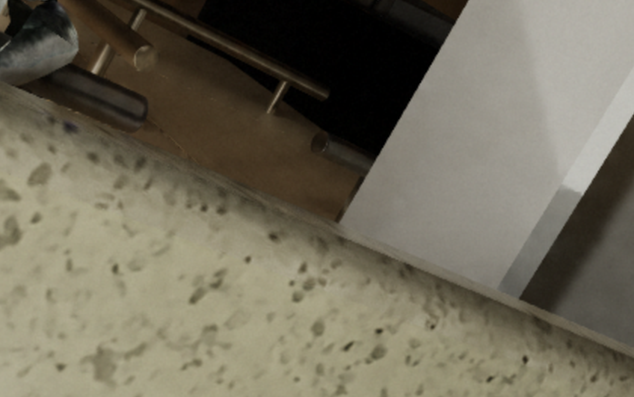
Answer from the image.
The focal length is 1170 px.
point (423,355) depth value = 12.2 inches
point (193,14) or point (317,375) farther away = point (193,14)
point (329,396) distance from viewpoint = 11.7 inches
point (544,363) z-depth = 13.2 inches
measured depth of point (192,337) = 10.6 inches
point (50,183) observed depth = 9.3 inches
